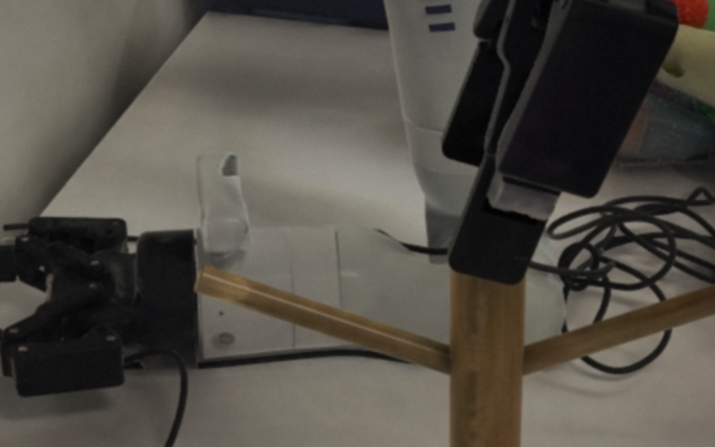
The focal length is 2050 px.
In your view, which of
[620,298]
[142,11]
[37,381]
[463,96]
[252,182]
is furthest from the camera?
[142,11]

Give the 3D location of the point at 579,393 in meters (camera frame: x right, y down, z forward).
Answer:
(0.124, 0.095, 1.147)

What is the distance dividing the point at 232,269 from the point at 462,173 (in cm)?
14.0

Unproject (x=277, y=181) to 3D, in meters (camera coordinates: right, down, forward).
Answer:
(-0.053, -0.028, 1.358)

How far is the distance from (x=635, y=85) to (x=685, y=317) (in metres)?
0.133

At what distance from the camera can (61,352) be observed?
43.18 inches

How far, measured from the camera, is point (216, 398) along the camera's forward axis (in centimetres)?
114.9

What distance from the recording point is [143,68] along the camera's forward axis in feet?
5.043

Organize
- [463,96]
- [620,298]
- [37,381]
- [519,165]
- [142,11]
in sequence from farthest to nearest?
[142,11], [620,298], [37,381], [463,96], [519,165]

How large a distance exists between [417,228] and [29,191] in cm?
26.1

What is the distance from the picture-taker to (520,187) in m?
0.546

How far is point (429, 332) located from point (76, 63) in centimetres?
39.0

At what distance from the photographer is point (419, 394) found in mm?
1149

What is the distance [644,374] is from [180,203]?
34.2 centimetres

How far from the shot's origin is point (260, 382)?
1161mm

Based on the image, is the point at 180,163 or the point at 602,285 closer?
the point at 602,285

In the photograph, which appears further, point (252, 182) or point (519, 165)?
point (252, 182)

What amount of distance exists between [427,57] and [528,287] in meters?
0.148

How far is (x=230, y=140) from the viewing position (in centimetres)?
140.6

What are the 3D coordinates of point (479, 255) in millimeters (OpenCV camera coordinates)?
(34, 9, 571)

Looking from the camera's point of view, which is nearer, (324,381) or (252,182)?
(324,381)

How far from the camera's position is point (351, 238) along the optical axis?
3.795 ft

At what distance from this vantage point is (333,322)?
628 mm
